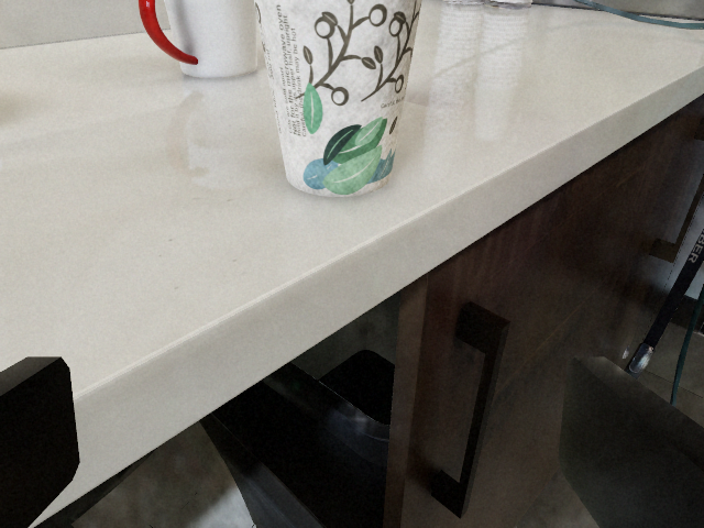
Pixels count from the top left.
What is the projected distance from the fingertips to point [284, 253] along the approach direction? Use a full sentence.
Measured along the approach axis, the fingertips are short of point [284, 253] by 12.2 centimeters.
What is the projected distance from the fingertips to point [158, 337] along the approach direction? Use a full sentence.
Measured along the approach axis, the fingertips are short of point [158, 337] by 7.1 centimeters.
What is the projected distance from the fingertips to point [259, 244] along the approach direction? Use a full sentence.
Measured along the approach axis, the fingertips are short of point [259, 244] by 12.8 centimeters.
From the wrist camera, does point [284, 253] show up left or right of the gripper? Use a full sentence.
Aligning the TCP with point [284, 253] requires a shift to the left.
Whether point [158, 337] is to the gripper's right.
no
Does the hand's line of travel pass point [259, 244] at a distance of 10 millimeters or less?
no
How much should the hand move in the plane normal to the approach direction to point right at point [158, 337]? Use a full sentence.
Aligning the claw with point [158, 337] in the gripper frame takes 6.0 centimeters to the left and 1.4 centimeters down.
